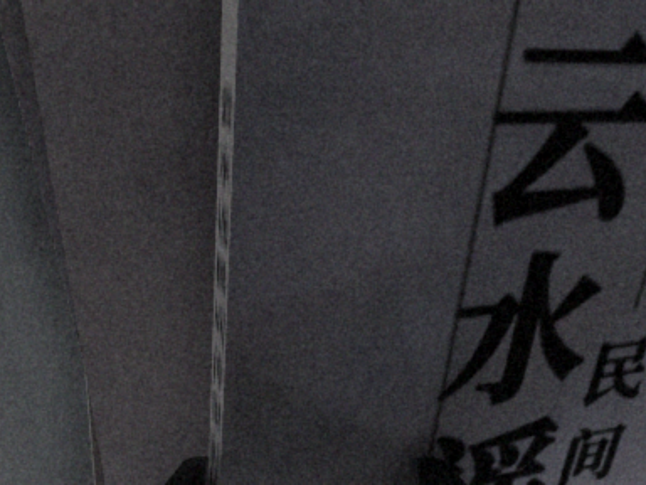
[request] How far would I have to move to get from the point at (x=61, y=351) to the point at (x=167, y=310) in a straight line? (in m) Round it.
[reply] About 0.05 m apart.
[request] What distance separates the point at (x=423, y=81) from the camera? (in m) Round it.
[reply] 0.07 m, roughly.
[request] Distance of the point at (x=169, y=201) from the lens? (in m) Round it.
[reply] 0.11 m, roughly.
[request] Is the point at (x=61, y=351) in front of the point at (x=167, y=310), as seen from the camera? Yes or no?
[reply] No
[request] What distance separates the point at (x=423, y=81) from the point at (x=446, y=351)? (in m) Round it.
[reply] My estimate is 0.03 m.
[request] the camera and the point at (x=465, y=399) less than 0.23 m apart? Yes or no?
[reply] Yes
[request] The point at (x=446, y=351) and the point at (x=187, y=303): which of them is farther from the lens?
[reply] The point at (x=187, y=303) is more distant.
